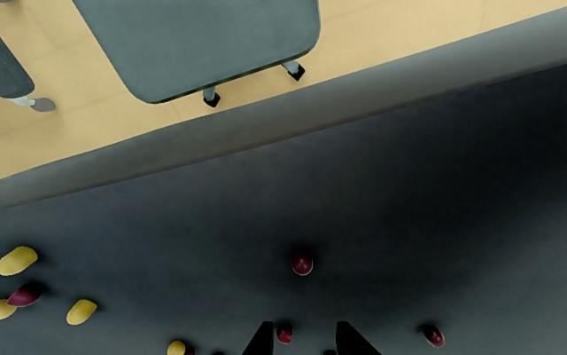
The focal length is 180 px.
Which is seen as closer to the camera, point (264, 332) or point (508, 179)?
point (264, 332)

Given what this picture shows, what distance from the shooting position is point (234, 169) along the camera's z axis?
0.282 ft

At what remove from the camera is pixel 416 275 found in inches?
4.89

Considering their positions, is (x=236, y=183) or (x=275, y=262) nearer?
(x=236, y=183)

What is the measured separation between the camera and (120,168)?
11.0cm

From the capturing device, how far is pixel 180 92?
0.418 m

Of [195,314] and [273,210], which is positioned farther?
[195,314]

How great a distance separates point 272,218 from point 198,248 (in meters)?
0.051

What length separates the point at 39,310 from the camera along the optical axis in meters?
0.147

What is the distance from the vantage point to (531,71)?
0.069m

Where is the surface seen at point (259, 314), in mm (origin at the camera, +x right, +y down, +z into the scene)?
(-20, 111, 149)

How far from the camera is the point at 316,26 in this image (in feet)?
1.177

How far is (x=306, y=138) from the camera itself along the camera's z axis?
80 millimetres

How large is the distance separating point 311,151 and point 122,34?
0.509 m

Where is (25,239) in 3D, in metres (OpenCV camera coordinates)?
(-0.152, 0.036, 0.109)

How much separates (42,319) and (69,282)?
2.81 inches

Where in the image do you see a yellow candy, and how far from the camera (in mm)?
(11,265), 104 mm

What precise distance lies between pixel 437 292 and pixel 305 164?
5.64 inches

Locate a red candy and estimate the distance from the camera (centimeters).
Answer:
[299, 263], 10.4 centimeters
